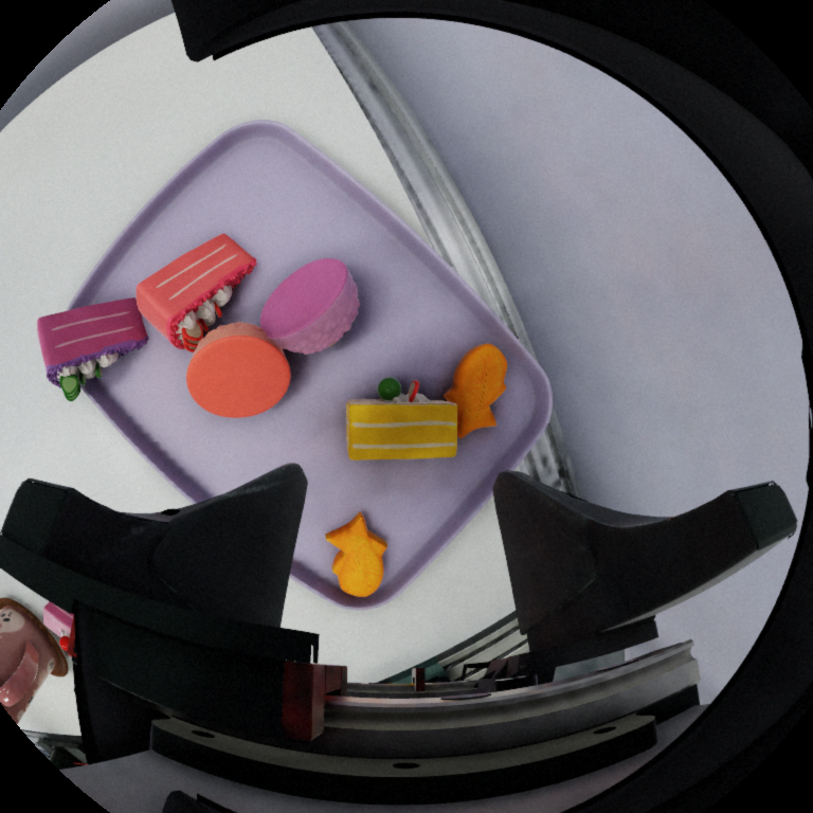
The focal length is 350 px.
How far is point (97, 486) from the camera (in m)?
0.18
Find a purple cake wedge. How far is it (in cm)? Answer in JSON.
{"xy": [80, 357], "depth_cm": 13.4}
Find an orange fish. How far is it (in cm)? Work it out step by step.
Pixel: (466, 392)
Opposite edges: (462, 438), (487, 343)
Span in the image = sqrt((487 - 462)**2 + (438 - 343)**2) = 98 px
Actual span ~ 6.5 cm
Distance = focal length * actual span / span in the image = 350 * 6.5 / 98 = 23.2 cm
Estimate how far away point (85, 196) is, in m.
0.15
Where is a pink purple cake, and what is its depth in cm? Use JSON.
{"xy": [319, 313], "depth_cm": 15.6}
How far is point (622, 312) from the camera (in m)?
0.19
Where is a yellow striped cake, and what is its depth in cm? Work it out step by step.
Pixel: (408, 419)
Opposite edges: (346, 419), (457, 417)
Span in the image = sqrt((457 - 346)**2 + (419 - 417)**2) = 111 px
Actual span ~ 6.5 cm
Distance = focal length * actual span / span in the image = 350 * 6.5 / 111 = 20.5 cm
